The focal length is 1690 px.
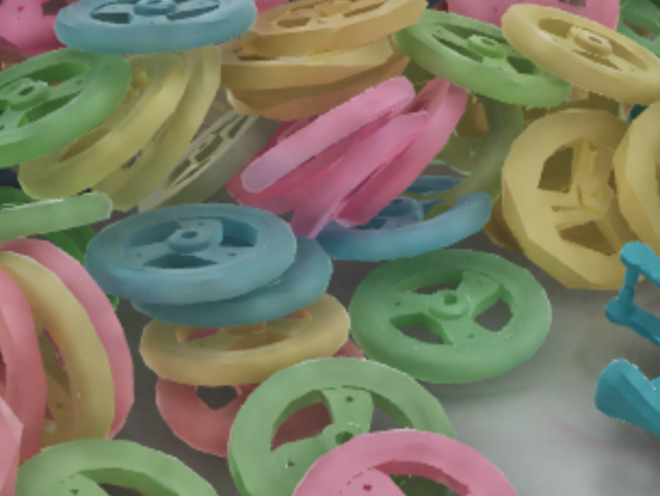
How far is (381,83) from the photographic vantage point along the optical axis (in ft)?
0.838

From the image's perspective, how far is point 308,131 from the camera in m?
0.249

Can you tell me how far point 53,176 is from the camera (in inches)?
9.64

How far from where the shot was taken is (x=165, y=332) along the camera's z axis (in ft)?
0.805

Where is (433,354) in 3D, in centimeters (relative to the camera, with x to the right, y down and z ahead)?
(1.5, 1.5, 24.2)

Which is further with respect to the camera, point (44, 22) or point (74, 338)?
point (44, 22)

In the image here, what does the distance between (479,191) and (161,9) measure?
5.7cm

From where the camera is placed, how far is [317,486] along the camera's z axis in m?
0.211

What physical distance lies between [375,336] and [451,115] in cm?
3.7

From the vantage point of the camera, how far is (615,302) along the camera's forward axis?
0.244m

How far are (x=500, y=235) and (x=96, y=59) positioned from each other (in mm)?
69

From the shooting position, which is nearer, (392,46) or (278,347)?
(278,347)

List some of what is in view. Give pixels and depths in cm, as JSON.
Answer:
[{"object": "green wheel", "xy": [472, 356], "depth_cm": 24.1}, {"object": "blue wheel", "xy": [189, 20], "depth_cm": 24.7}]

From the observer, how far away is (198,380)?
0.765 feet

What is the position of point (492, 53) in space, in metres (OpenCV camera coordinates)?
(0.026, -0.031, 0.268)

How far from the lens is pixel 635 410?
22.2 cm

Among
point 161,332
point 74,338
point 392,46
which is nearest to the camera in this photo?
point 74,338

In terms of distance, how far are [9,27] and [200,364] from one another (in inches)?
2.76
